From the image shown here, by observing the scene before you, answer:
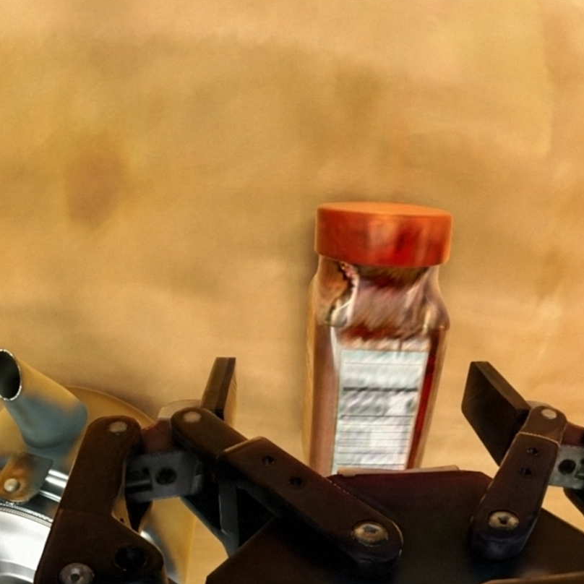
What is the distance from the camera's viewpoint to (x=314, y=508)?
75 millimetres

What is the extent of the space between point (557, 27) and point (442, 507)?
180 mm

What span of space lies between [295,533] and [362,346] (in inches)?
2.70

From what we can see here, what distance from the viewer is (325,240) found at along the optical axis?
0.450 ft

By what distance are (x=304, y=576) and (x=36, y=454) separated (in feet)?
0.37

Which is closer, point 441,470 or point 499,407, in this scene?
point 441,470

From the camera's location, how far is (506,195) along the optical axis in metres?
0.17

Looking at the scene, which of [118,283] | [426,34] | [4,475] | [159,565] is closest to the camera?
[159,565]

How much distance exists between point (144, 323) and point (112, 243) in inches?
1.38

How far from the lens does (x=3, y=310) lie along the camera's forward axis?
0.17 meters

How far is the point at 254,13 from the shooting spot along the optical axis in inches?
5.64

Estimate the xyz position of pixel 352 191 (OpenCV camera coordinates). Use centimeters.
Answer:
(2.2, -3.7, 16.4)

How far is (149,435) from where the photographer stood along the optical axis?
0.11 meters

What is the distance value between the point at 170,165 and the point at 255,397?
101 millimetres

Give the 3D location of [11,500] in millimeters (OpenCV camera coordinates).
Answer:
(-88, 63, 113)

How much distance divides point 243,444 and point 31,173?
0.14 metres

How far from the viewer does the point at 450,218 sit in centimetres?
13.2

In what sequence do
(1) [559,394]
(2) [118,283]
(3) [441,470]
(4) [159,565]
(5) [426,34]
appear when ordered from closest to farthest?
(4) [159,565], (3) [441,470], (5) [426,34], (2) [118,283], (1) [559,394]

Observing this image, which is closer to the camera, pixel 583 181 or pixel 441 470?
pixel 441 470

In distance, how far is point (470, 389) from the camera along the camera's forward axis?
0.15 meters

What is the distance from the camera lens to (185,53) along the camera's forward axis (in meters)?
0.15

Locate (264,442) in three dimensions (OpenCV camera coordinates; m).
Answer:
(-0.006, 0.032, 0.094)

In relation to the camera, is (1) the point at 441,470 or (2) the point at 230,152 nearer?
(1) the point at 441,470
